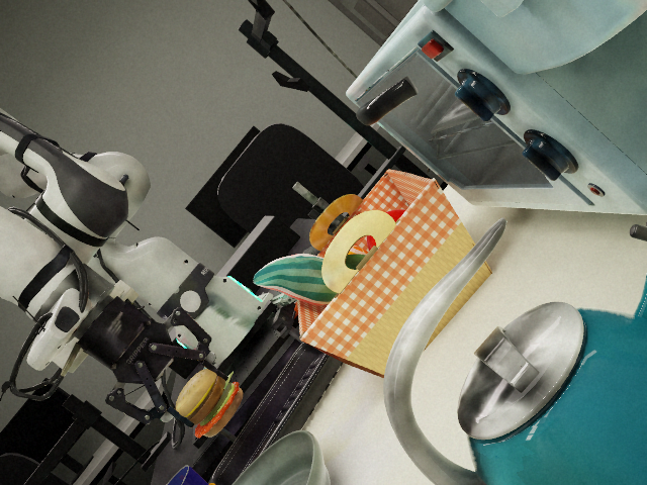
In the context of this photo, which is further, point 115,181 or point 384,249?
point 115,181

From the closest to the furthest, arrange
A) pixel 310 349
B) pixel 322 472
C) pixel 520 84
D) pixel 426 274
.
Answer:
pixel 520 84, pixel 322 472, pixel 426 274, pixel 310 349

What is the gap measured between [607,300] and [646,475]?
0.652 feet

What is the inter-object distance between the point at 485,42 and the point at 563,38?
2.68 inches

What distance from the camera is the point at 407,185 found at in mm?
746

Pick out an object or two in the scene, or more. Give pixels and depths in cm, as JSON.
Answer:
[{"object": "kettle lid", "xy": [523, 370], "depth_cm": 27.7}, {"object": "toy hamburger", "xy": [220, 400], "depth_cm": 85.4}]

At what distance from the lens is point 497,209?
2.419 feet

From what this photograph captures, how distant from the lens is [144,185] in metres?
1.181

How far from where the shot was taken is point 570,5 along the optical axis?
11.31 inches

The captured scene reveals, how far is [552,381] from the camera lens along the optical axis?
0.267 metres

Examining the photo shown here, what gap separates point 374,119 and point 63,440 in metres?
1.062

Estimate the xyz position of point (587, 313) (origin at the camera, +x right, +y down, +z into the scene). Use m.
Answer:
(0.111, 0.030, 0.295)

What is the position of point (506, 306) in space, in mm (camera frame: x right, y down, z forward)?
(145, 51, 551)

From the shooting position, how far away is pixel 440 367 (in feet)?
1.901

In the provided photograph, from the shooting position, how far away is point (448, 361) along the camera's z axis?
57.4 cm

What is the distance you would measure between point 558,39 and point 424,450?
0.185 meters

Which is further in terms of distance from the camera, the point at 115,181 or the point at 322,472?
the point at 115,181

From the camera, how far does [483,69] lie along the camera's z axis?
1.276 ft
